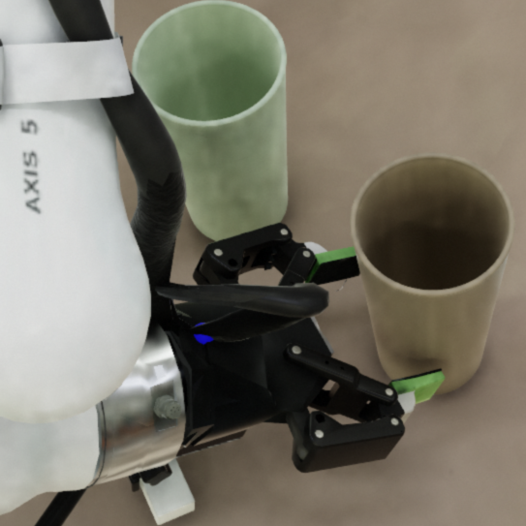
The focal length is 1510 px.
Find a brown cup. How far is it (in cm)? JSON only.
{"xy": [430, 207], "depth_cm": 87.0}
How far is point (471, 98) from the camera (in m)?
1.04
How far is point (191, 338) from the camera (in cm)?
77.8
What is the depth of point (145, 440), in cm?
75.3
